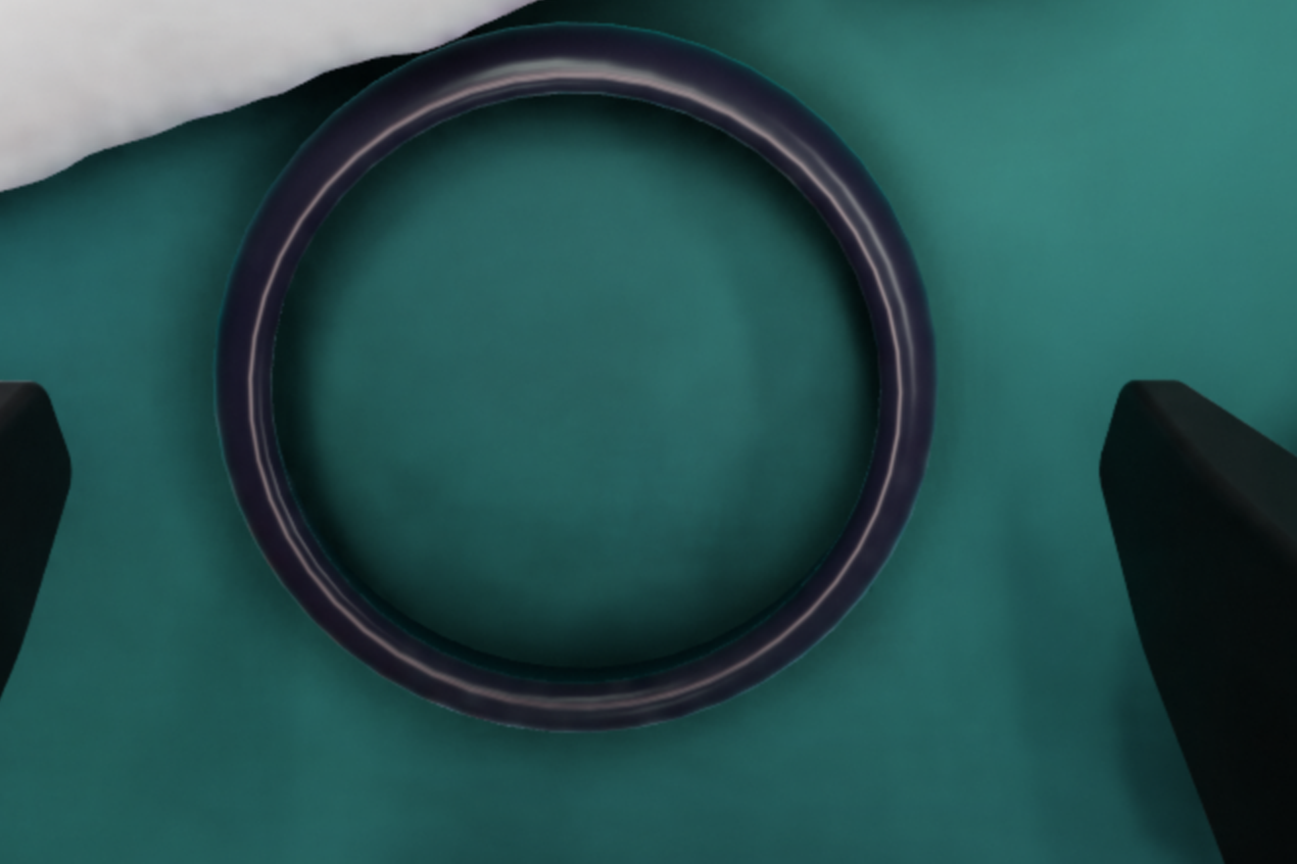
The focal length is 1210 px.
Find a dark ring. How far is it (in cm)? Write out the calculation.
Location: (629, 63)
Edge pixels: (214, 377), (938, 377)
Span in the image = 938 - 214 = 724 px
True span: about 7.7 cm
Distance = focal length * true span / span in the image = 1210 * 7.7 / 724 = 12.9 cm
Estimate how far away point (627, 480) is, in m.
0.146
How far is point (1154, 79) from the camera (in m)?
0.138
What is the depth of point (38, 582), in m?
0.095
